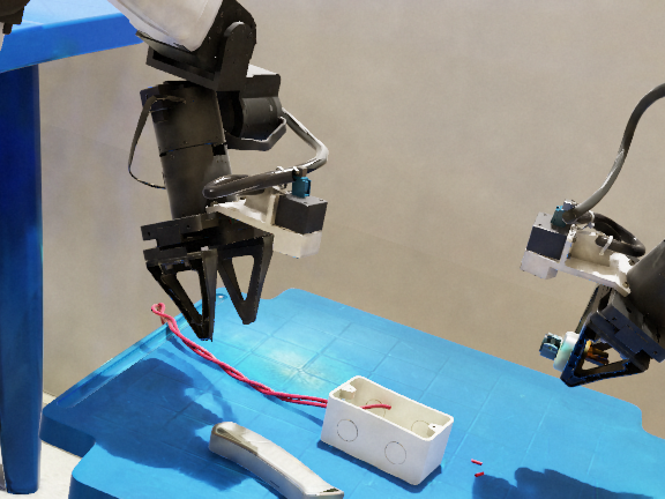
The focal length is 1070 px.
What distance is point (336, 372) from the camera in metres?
1.080

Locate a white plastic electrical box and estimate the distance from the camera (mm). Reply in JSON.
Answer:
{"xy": [390, 445], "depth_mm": 913}

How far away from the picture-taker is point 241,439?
88.7 cm

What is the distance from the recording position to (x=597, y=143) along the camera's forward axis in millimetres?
1316

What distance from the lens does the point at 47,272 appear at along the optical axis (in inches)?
64.18

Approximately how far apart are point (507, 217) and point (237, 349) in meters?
0.457

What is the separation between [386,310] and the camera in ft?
4.797

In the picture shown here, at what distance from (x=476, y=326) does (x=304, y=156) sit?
1.063ft

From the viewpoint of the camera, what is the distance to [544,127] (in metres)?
1.332

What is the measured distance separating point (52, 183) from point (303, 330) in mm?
607

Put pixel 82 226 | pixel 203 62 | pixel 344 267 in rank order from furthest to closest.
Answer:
pixel 82 226
pixel 344 267
pixel 203 62

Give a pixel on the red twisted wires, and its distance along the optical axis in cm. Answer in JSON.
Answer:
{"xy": [251, 384], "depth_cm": 101.0}

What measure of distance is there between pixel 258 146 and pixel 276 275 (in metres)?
0.587

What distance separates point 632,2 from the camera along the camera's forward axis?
4.144 feet

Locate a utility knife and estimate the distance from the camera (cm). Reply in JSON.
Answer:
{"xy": [240, 449], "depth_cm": 87.7}

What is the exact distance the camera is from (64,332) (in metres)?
1.648

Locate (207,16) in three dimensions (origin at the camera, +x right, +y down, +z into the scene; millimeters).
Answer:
(-96, -179, 821)

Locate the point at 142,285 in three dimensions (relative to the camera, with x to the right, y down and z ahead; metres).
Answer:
(-0.281, 0.054, 1.580)

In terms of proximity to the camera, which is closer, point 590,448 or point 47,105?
point 590,448

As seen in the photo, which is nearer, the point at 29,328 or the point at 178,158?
the point at 178,158
